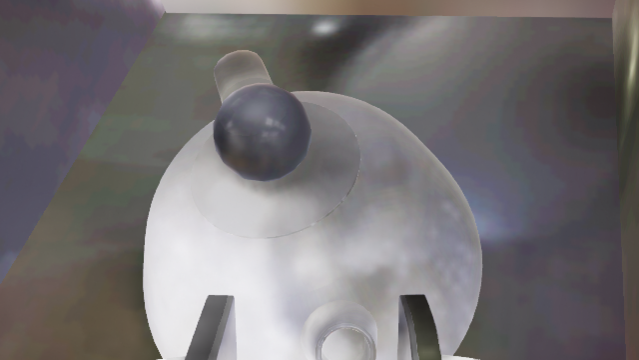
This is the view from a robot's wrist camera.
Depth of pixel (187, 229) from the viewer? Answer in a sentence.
Seen from the camera, pixel (187, 229) lies at a depth of 0.194 metres.
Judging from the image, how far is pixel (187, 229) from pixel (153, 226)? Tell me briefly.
The 3D distance between pixel (187, 229) and pixel (153, 226) comes to 0.020 metres.
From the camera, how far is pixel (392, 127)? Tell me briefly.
The image puts pixel (392, 127) at a depth of 0.212 metres.
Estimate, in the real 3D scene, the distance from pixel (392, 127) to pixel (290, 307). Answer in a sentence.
A straight line from pixel (392, 127) to pixel (290, 307) would be 0.073 metres long.
